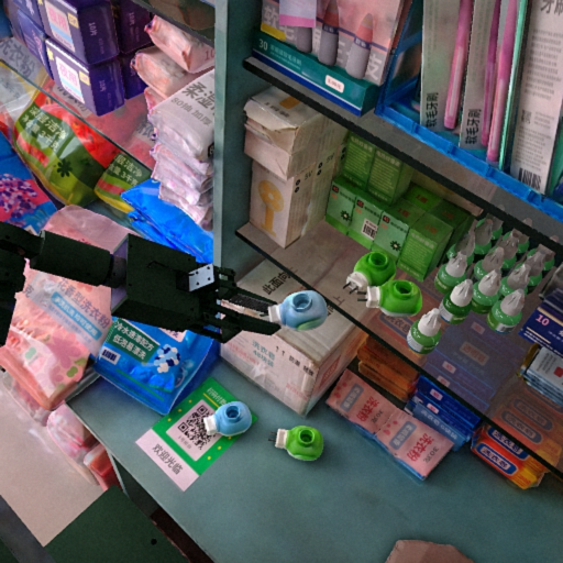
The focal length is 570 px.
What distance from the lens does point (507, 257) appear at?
844mm

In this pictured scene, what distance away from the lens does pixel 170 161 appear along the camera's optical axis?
81.9cm

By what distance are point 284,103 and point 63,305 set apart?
0.554 m

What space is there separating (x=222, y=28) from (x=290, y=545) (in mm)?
728

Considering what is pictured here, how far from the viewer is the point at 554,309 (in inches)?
29.80

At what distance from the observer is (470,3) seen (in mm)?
513

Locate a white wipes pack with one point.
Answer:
[191, 112]

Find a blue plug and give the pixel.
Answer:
[295, 310]

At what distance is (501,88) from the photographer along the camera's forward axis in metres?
0.522

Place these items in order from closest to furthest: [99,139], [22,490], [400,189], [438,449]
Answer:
[400,189], [438,449], [99,139], [22,490]

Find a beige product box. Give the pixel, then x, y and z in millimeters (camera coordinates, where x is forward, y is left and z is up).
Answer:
(269, 194), at (817, 17, 126)

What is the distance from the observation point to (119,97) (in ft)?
3.413

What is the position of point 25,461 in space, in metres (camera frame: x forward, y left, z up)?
(1.492, 0.671, -0.472)

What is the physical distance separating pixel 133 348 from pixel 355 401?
15.73 inches

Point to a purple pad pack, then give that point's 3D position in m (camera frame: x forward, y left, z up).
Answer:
[70, 76], at (1.009, 0.374, 0.364)

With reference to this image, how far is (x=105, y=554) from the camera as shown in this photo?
1.080 meters

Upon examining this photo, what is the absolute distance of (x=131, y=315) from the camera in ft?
2.104

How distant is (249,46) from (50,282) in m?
0.585

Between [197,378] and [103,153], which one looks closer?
[197,378]

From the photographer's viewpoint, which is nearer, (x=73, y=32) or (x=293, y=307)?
(x=293, y=307)

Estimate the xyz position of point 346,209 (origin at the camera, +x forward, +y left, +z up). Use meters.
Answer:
(0.865, -0.100, 0.110)
